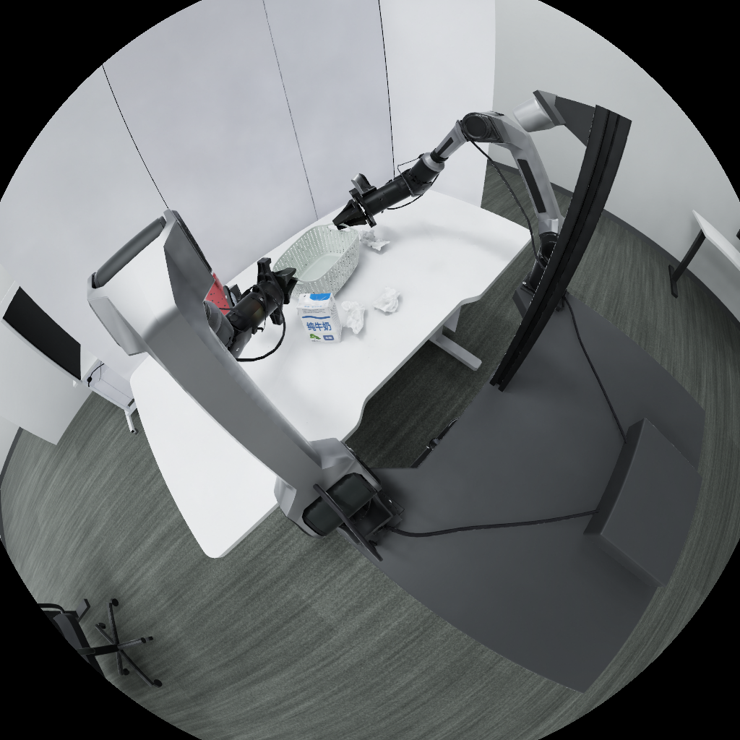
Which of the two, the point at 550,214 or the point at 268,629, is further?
the point at 268,629

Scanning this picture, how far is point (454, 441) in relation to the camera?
1.412 feet

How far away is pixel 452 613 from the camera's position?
0.29m

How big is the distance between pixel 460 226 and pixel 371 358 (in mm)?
533

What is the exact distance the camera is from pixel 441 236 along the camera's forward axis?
72.4 centimetres

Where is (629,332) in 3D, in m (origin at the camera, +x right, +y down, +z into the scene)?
(1.770, -0.259, 1.315)

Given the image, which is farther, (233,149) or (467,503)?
(233,149)

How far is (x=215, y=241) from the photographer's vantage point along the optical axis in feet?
2.07

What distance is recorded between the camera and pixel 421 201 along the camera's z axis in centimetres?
83.8

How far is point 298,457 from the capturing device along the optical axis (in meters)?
0.22

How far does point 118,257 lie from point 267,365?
1.450 feet

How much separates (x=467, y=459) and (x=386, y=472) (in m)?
0.13

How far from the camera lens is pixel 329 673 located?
2.256 feet

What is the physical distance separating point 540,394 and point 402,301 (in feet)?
1.16

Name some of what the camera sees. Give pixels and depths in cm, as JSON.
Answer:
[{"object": "green basket", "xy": [324, 266], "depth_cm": 70.2}]

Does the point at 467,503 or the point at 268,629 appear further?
the point at 268,629

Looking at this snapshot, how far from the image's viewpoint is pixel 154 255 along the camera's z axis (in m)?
0.14

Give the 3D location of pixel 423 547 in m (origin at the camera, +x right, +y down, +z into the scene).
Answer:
(0.080, 0.265, 0.355)
